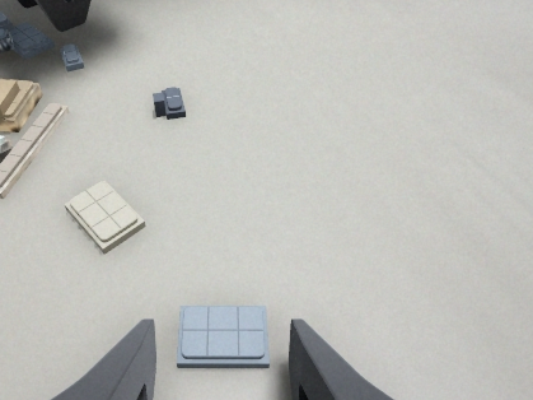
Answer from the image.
Prompt: Let's figure out how wide the blue-grey plate at (197, 336) is.
Response: 1.5 cm

Prompt: Could you tell me the width of the small beige-grey plate at (111, 232)?
Response: 1.6 cm

Prompt: If you measured the blue-grey plate at (197, 336) with a tape, what would you get along its longest side?
Response: 2.4 cm

Prompt: Give me the depth of the small beige-grey plate at (111, 232).
Response: 14.7 cm

